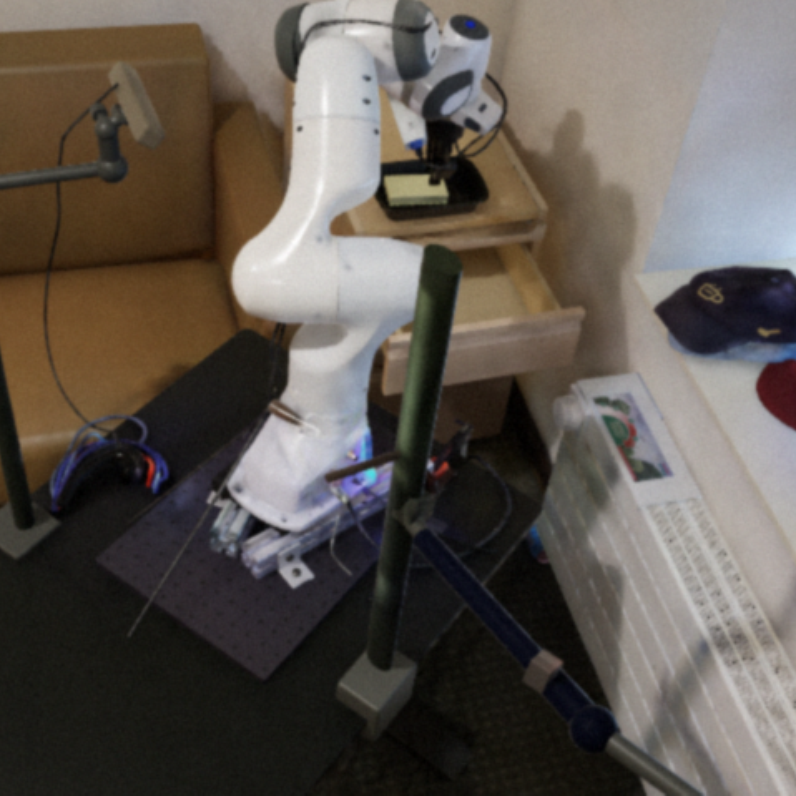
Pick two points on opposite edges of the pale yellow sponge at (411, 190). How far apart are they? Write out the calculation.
Actual span ~ 11.8 cm
Edges: (385, 190), (446, 190)
Apparent span = 446 - 385 = 61 px
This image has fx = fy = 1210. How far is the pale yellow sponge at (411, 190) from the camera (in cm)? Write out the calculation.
Distance from the camera = focal length * actual span / apparent span = 1210 * 11.8 / 61 = 234.1 cm
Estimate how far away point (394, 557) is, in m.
1.40
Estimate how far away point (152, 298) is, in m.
2.47
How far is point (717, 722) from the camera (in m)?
1.86
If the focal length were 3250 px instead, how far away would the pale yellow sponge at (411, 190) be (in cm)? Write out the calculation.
Distance from the camera = focal length * actual span / apparent span = 3250 * 11.8 / 61 = 628.7 cm
